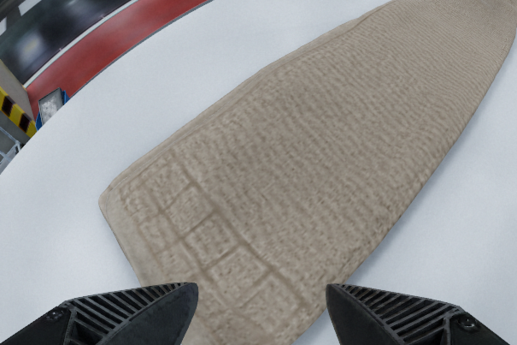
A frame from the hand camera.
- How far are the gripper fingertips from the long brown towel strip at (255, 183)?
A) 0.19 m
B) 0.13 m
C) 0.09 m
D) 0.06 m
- C)
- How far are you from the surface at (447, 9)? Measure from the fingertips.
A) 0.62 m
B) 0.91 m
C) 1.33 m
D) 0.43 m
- D)
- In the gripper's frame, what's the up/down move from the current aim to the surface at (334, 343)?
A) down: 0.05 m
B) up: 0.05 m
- A)
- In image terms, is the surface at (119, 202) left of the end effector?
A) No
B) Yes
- B)
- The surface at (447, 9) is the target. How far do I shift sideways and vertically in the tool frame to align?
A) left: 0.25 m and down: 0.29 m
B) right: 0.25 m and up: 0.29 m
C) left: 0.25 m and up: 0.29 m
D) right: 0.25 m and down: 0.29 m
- B)
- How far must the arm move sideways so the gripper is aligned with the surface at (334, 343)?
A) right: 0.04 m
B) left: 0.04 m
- A)
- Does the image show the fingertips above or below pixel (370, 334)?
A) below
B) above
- B)
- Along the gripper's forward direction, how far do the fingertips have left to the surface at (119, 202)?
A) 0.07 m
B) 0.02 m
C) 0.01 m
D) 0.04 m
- A)
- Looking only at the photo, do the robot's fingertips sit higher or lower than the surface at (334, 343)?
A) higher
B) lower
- A)
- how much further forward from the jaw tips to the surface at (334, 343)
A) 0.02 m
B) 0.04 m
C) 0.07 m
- B)
